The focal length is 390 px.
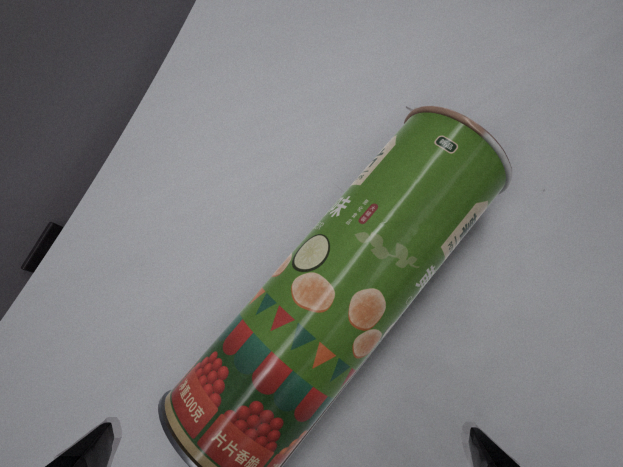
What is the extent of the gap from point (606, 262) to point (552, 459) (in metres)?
0.109

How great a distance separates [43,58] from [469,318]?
2.132 ft

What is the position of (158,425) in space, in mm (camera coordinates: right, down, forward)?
(-93, 117, 239)

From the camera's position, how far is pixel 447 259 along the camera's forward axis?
239 millimetres

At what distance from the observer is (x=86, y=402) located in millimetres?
253

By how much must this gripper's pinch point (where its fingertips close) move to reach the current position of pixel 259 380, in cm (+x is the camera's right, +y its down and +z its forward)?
(-1.7, 1.0, 7.0)

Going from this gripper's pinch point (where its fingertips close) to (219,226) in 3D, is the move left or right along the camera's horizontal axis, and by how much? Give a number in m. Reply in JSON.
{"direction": "left", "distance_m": 0.060}

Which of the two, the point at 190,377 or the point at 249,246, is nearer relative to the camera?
the point at 190,377

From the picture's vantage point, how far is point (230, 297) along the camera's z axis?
25.8 centimetres

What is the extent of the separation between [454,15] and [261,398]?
0.985 feet

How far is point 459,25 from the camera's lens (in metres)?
0.295

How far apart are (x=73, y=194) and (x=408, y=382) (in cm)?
66.3

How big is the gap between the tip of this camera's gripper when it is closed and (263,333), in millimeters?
79

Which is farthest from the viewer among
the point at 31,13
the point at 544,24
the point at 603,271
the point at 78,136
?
the point at 78,136

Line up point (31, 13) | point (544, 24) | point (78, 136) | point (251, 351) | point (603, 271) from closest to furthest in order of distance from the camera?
1. point (251, 351)
2. point (603, 271)
3. point (544, 24)
4. point (31, 13)
5. point (78, 136)

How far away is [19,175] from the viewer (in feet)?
1.906

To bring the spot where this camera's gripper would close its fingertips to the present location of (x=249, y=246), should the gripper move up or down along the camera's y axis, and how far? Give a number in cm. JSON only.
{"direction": "up", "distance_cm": 4.5}

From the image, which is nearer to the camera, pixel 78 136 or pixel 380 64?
pixel 380 64

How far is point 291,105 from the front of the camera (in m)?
0.301

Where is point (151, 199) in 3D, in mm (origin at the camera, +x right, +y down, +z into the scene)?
(-121, -26, 297)

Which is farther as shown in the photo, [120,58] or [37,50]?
[120,58]

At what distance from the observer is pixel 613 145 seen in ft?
0.795

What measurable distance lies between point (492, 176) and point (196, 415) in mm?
178

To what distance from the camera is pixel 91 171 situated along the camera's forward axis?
69.0cm

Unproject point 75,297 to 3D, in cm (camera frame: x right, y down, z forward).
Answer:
(-16.9, 4.5, 28.1)

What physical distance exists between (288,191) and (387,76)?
11.5 cm

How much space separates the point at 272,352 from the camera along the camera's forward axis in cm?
17.3
